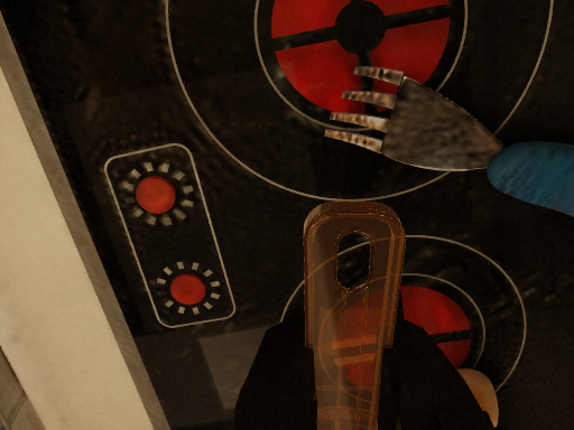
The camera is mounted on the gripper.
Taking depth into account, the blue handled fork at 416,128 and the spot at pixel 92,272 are twelve centimetres apart.
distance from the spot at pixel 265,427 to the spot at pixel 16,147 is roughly twelve centimetres
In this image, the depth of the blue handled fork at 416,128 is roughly seventeen centimetres.
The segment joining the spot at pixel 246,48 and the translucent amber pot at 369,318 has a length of eight centimetres.
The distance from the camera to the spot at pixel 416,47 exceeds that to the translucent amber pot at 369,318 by three centimetres.
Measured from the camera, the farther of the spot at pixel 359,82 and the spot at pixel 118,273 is the spot at pixel 118,273.
